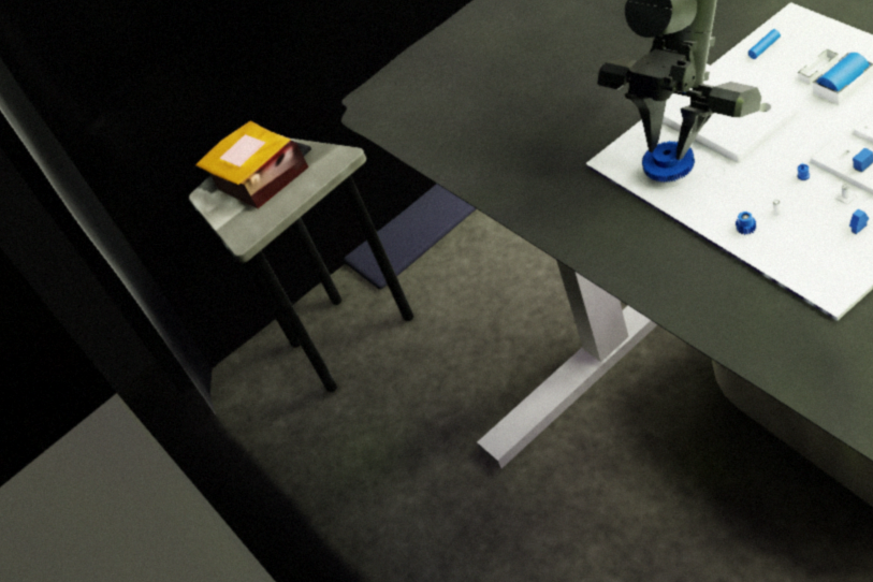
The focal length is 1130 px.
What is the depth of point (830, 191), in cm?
129.8
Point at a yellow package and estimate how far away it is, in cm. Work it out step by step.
Location: (244, 145)
Edges: (214, 176), (268, 130)
Apparent size = √((268 - 214)² + (176 - 130)²) = 71 px
Physical size ≈ 13.9 cm
Depth = focal length · physical size / apparent size = 1130 · 13.9 / 71 = 221.2 cm
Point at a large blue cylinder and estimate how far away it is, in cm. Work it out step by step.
Location: (856, 62)
Edges: (827, 86), (863, 56)
Apparent size = √((863 - 827)² + (86 - 56)²) = 47 px
Physical size ≈ 6.0 cm
Depth = focal length · physical size / apparent size = 1130 · 6.0 / 47 = 144.3 cm
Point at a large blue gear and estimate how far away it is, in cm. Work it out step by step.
Location: (663, 154)
Edges: (642, 161), (694, 161)
Apparent size = 694 - 642 = 52 px
Physical size ≈ 6.3 cm
Depth = focal length · physical size / apparent size = 1130 · 6.3 / 52 = 136.9 cm
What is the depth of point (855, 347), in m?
1.157
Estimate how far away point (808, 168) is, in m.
1.313
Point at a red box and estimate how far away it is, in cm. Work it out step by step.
Location: (275, 180)
Edges: (226, 193), (305, 162)
Apparent size = √((305 - 226)² + (193 - 162)²) = 85 px
Physical size ≈ 16.8 cm
Depth = focal length · physical size / apparent size = 1130 · 16.8 / 85 = 223.3 cm
